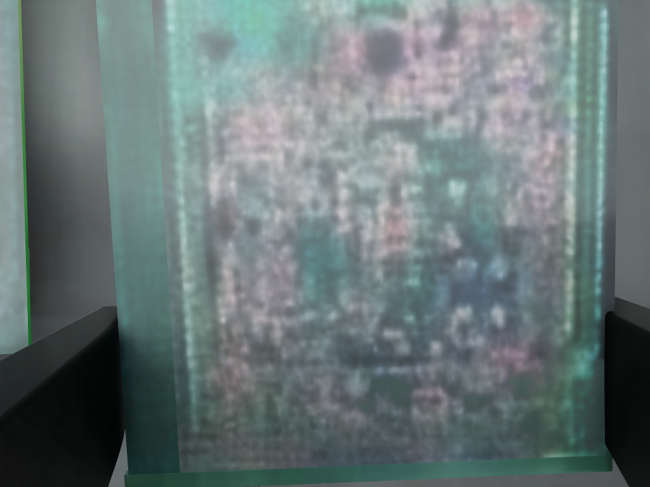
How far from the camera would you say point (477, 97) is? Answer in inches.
3.7 in.

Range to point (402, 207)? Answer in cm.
9.5 cm.

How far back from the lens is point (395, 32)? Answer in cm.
9.2 cm.

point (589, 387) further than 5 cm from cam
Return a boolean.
True

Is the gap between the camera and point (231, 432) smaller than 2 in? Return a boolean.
False

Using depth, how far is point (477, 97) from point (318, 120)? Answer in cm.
2.2 cm.

